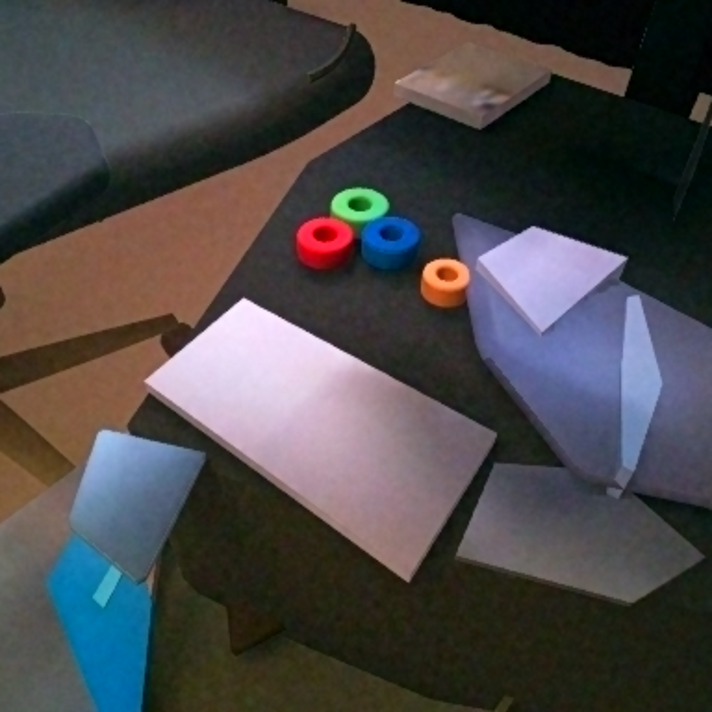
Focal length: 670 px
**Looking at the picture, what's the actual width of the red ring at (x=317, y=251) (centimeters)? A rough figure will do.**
3 centimetres.

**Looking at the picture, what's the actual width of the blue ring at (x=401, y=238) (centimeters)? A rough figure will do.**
4 centimetres.

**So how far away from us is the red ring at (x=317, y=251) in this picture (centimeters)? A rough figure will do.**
40 centimetres.

